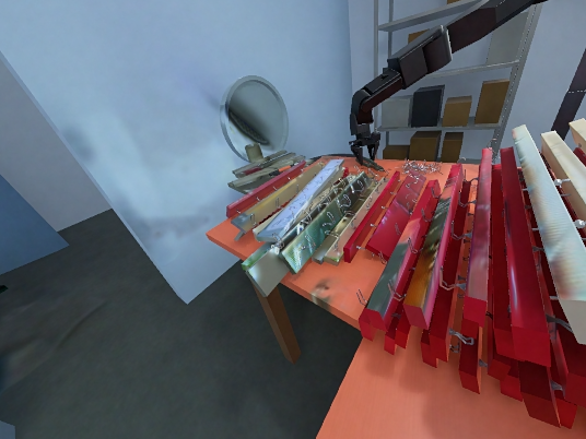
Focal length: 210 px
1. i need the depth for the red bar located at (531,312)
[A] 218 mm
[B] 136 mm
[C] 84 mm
B
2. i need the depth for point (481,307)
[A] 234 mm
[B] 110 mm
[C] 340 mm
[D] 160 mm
D
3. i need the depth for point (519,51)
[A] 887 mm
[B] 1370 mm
B
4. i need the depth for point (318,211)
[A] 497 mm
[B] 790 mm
A
